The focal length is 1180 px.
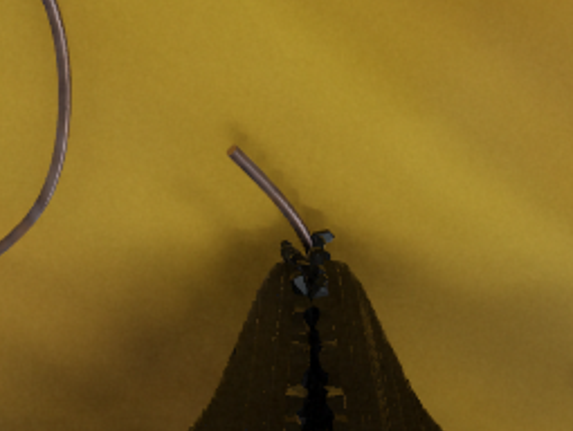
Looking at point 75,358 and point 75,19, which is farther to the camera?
point 75,358

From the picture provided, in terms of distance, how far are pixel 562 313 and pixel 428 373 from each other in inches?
0.85

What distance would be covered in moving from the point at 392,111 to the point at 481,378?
0.05 meters

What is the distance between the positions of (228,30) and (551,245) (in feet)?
0.17

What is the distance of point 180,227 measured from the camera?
0.15m

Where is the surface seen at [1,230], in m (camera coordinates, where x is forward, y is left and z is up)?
(0.149, 0.036, -0.002)

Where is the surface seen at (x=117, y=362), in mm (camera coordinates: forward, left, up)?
(167, 24, -21)

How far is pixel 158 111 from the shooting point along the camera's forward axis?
0.446 feet

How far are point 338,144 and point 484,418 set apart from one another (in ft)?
0.19

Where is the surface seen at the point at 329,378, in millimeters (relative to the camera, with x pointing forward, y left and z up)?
(110, -4, -15)

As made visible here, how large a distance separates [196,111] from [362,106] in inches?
0.75

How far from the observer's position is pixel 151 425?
17.6 centimetres

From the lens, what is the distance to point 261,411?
10.5 cm

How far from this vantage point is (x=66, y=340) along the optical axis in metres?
0.16

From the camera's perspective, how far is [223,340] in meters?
0.16

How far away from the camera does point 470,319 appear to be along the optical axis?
0.16 m

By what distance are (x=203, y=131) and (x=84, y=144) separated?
0.047 ft

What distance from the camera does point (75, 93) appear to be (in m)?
0.13

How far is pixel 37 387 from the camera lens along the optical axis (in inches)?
6.72
